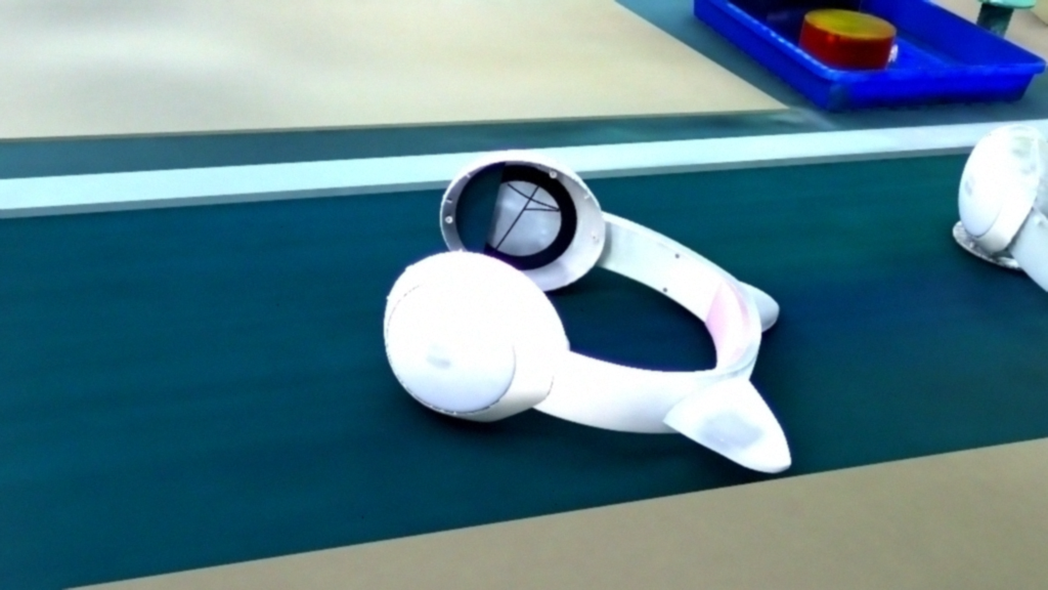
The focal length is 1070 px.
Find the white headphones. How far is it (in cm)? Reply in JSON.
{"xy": [500, 353], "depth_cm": 45.9}
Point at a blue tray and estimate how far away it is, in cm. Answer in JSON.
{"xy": [981, 58], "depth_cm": 97.0}
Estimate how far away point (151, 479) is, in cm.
45.0
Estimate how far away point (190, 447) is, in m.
0.470
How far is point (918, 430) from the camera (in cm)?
52.2
